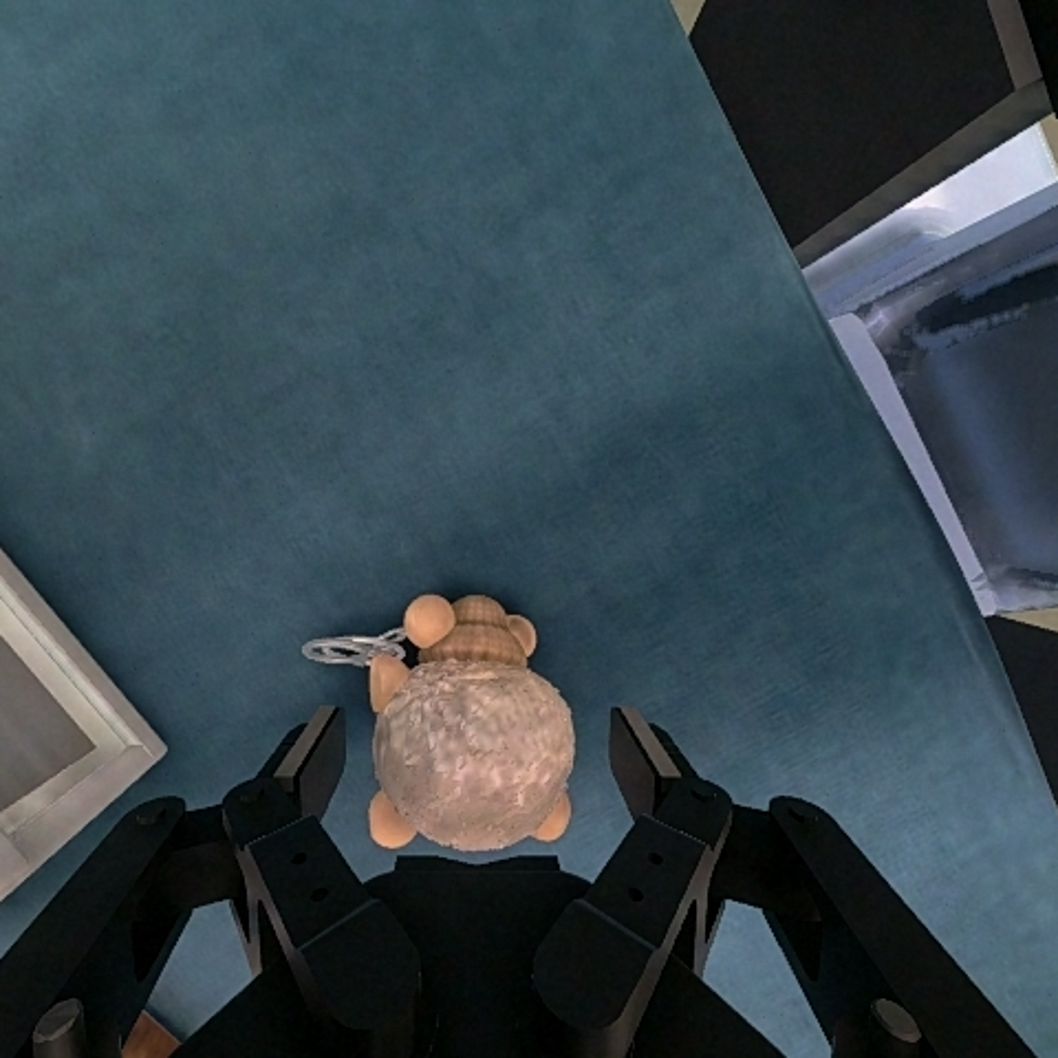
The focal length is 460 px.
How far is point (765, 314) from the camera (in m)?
0.168
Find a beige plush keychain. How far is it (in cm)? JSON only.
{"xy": [508, 735], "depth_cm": 12.3}
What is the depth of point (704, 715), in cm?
18.6
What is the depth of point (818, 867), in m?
0.085
